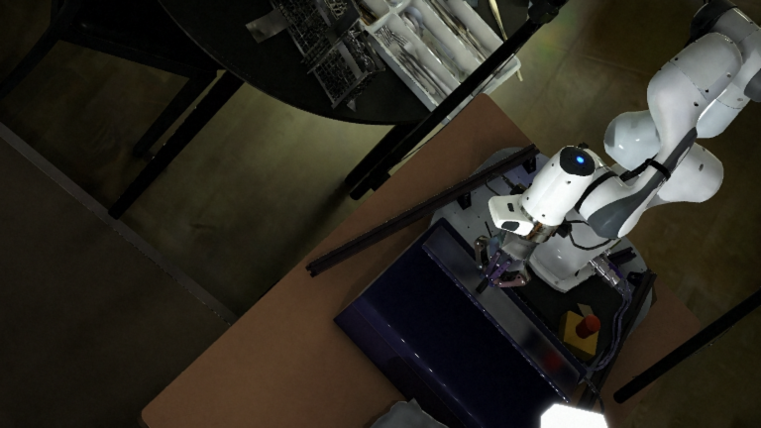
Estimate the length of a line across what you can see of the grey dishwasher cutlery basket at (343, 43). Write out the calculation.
Actual size ≈ 14.2 cm
Opposite edges: (302, 55), (359, 25)
Size in pixels = √((359 − 302)² + (55 − 25)²) = 64 px
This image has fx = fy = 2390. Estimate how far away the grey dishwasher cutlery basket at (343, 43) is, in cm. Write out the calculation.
Distance from the camera = focal length × actual size / size in pixels = 2390 × 14.2 / 64 = 530.3 cm
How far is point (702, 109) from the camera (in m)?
4.37
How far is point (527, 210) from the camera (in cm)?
432.4
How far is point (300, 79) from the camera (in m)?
5.09
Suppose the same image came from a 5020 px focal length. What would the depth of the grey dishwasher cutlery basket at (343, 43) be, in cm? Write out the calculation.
Distance from the camera = focal length × actual size / size in pixels = 5020 × 14.2 / 64 = 1113.8 cm
